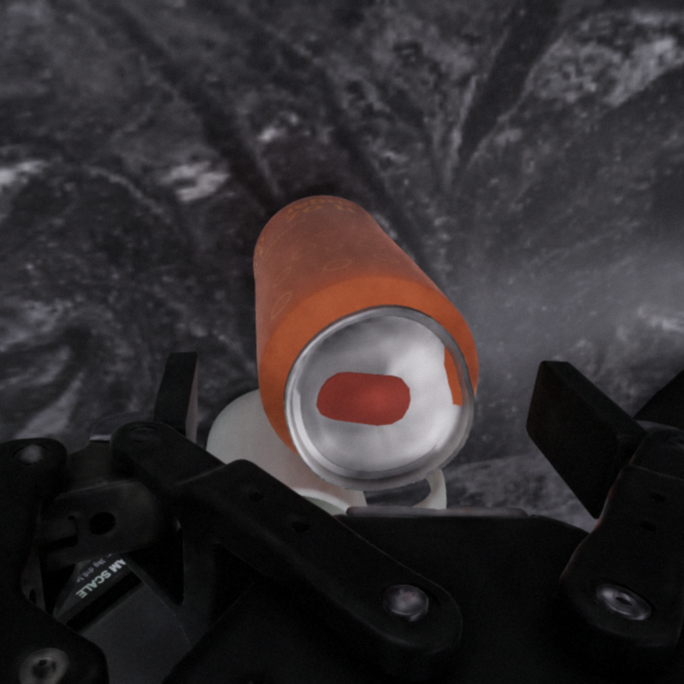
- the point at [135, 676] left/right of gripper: left
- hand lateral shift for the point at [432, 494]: right by 0.051m
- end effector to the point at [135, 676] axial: 0.113m
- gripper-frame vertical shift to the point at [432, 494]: down by 0.097m
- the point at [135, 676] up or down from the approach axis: down
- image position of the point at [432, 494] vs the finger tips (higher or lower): lower
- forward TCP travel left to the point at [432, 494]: 0.070m
